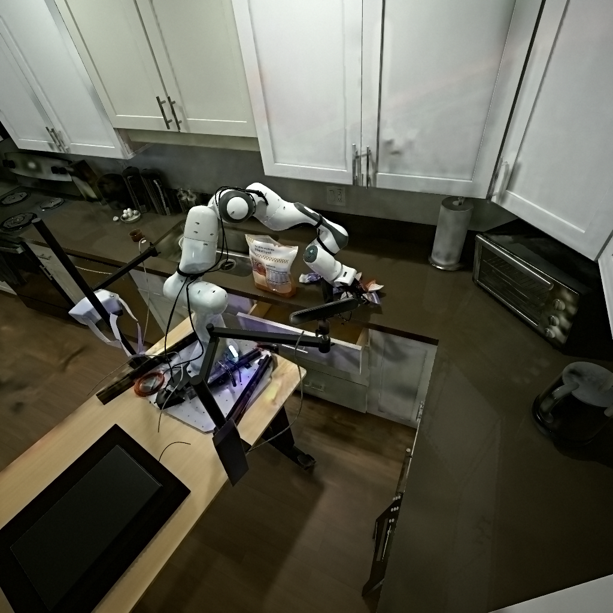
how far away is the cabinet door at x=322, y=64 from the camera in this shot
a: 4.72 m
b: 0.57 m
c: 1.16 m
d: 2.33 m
c
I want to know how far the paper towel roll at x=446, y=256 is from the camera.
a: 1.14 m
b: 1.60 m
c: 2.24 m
b
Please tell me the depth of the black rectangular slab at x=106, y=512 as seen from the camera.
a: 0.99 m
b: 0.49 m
a
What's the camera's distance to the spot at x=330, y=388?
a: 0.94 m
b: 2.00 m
b
